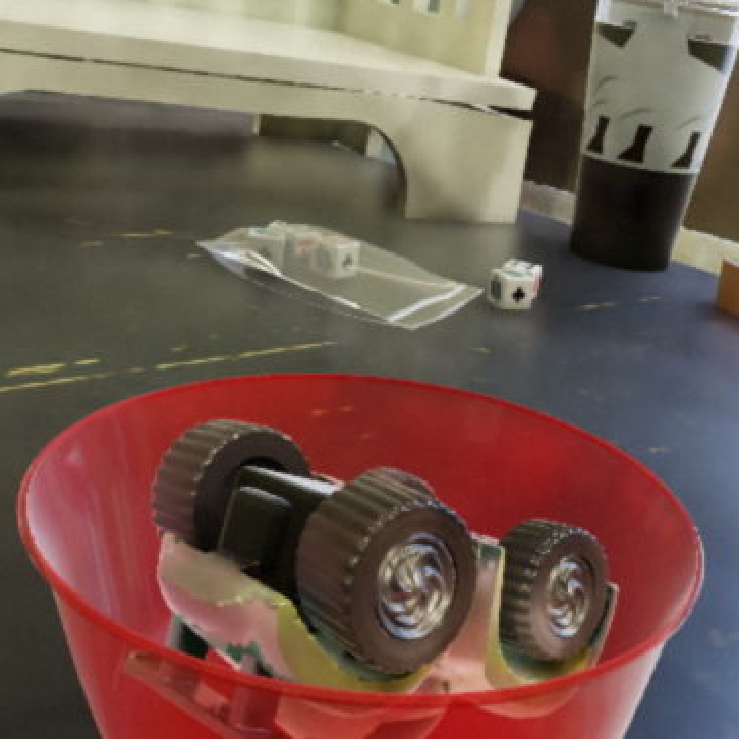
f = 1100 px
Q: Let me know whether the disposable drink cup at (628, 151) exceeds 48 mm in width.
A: Yes
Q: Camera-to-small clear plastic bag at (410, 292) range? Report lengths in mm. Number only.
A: 473
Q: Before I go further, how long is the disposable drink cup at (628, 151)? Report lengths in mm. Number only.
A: 149
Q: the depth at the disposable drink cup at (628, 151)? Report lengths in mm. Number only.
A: 611
